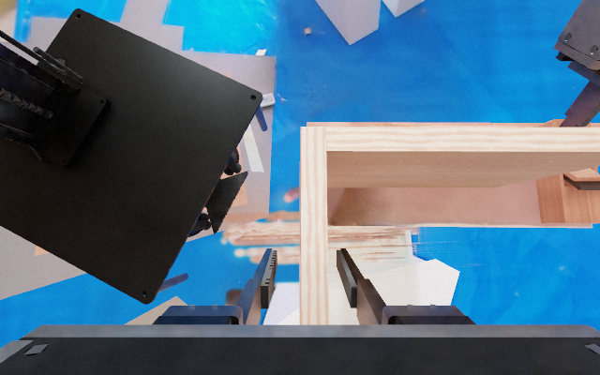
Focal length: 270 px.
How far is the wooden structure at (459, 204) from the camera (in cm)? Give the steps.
True size ≈ 4.3 cm
Opposite edges: (459, 187), (459, 226)
Size in the image = 226 − 187 = 39 px
Distance = focal length × true size ÷ size in the image = 270 × 4.3 ÷ 39 = 29.8 cm
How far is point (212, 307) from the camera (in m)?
0.09
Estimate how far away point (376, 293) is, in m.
0.12
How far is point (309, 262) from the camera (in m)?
0.15
